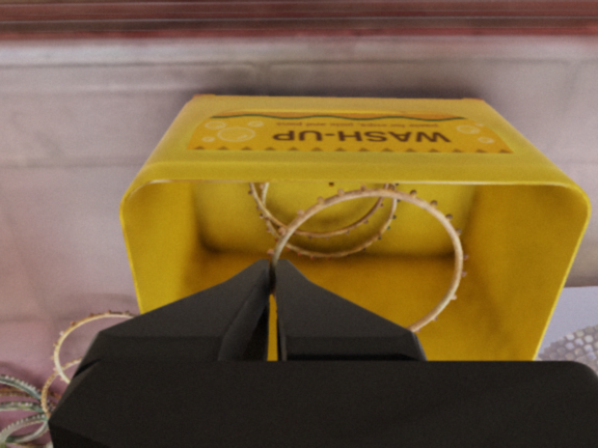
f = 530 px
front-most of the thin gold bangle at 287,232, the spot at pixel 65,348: the thin gold bangle at 287,232
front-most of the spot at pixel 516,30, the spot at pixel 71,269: the spot at pixel 516,30
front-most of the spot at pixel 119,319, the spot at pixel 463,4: the spot at pixel 463,4
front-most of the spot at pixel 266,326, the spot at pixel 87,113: the spot at pixel 266,326
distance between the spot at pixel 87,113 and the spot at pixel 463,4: 146 mm
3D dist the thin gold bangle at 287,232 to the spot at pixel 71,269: 144 mm
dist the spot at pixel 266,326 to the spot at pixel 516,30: 140 mm
